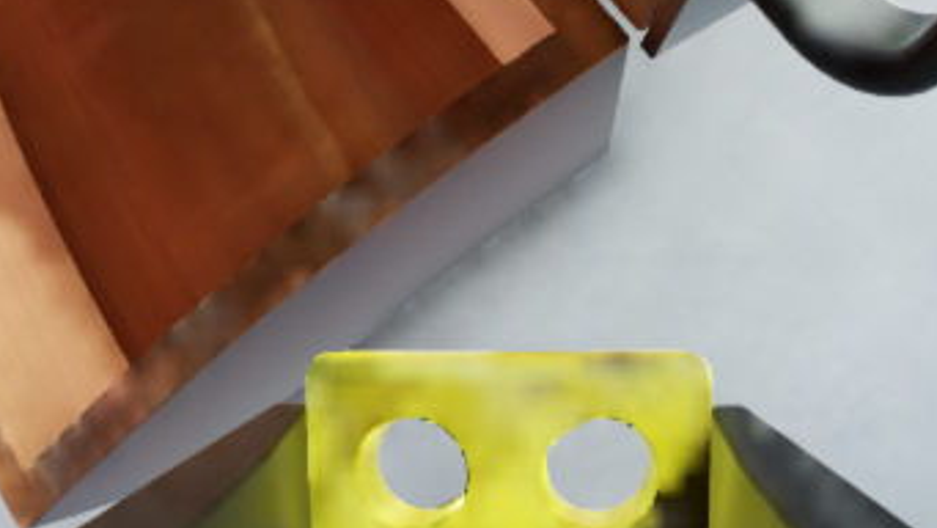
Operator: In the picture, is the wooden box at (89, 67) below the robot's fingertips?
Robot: No.
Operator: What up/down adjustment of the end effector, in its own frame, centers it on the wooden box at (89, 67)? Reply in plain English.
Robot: You'd move 0.037 m up.
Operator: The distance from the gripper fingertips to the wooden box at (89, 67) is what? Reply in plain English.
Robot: Approximately 0.174 m.
